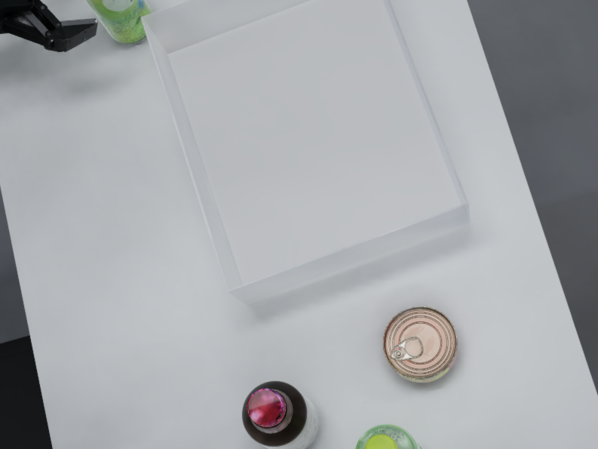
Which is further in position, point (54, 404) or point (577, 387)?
point (54, 404)

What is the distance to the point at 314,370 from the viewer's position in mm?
1294

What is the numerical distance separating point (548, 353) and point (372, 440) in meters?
0.252

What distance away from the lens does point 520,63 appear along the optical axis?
2.187 metres

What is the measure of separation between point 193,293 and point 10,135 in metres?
0.299

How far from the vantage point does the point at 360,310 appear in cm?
130.5

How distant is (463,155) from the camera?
1.335 m

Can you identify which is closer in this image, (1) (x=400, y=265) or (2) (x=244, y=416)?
(2) (x=244, y=416)

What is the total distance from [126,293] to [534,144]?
1.016 metres

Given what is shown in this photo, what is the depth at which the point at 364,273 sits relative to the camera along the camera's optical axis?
51.80 inches

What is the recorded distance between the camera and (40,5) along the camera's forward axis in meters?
1.304

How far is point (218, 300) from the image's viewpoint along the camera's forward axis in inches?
52.55

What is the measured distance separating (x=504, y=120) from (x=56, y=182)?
0.514m

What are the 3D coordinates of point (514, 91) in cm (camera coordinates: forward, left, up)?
(217.4, -38.7, 23.8)

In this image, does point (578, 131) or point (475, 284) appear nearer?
point (475, 284)

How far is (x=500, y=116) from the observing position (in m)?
1.341

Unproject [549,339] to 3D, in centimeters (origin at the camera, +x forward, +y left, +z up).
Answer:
(126.1, -26.3, -12.1)
